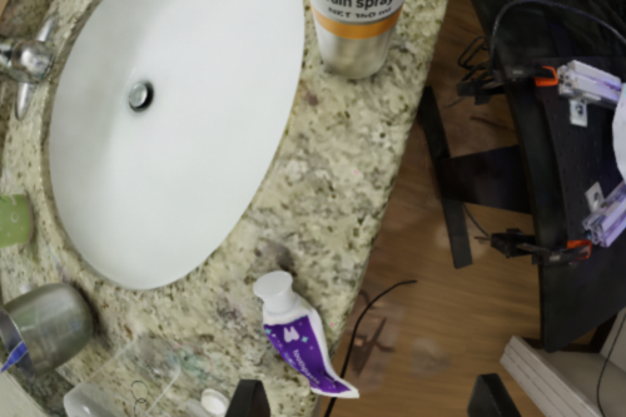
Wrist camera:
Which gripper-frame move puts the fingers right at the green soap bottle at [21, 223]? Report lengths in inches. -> 16.3 in left; 0.3 in up; 4.4 in forward
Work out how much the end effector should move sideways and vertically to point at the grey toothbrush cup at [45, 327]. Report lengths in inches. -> 11.8 in left; 2.8 in down
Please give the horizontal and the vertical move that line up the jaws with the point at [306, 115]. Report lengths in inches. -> 1.7 in left; 3.8 in up
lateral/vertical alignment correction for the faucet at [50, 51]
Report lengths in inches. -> 12.4 in left; 7.6 in up
